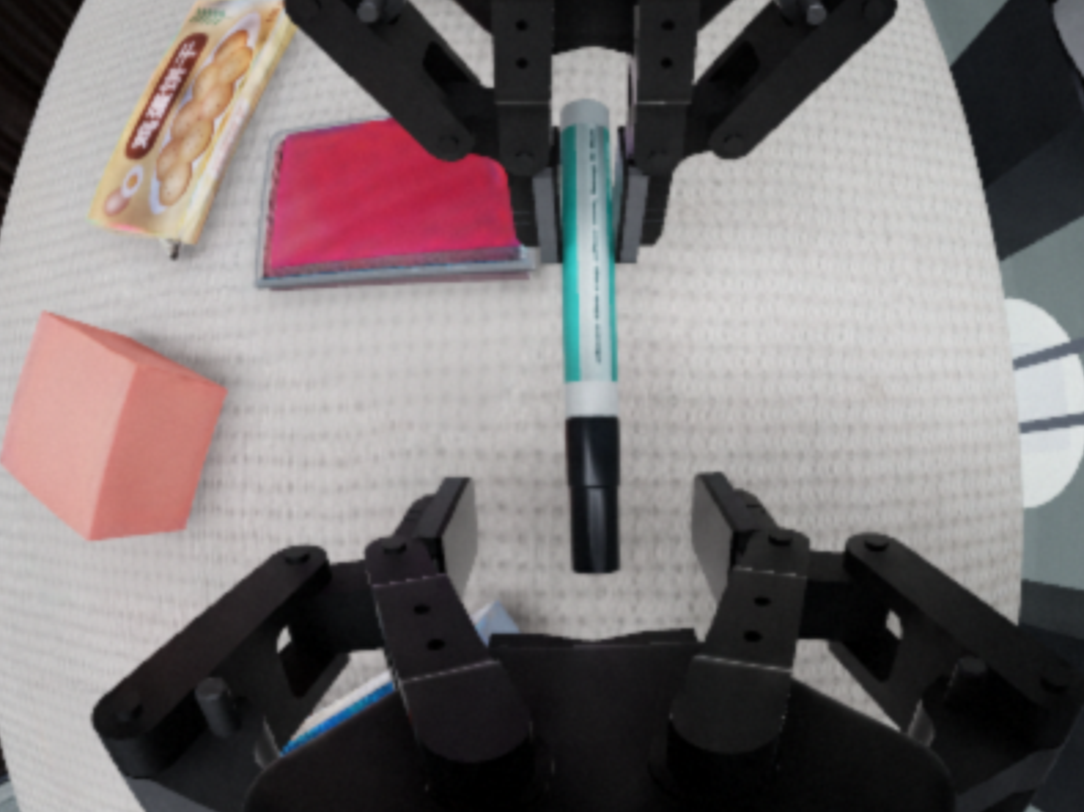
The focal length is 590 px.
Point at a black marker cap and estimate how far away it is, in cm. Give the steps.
Position in the image: (585, 470)
Endpoints: (592, 417), (592, 573)
Size in pixels = 573 - 417 = 156 px
Actual size ≈ 4.3 cm
Distance from the camera = focal length × actual size / size in pixels = 590 × 4.3 / 156 = 16.3 cm
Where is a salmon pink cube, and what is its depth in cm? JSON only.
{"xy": [89, 396], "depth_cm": 16.4}
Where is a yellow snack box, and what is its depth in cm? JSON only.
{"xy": [141, 190], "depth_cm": 22.5}
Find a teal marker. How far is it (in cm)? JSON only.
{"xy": [583, 187], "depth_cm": 17.3}
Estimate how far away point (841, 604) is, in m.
0.100
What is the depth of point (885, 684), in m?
0.087
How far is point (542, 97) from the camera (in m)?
0.116
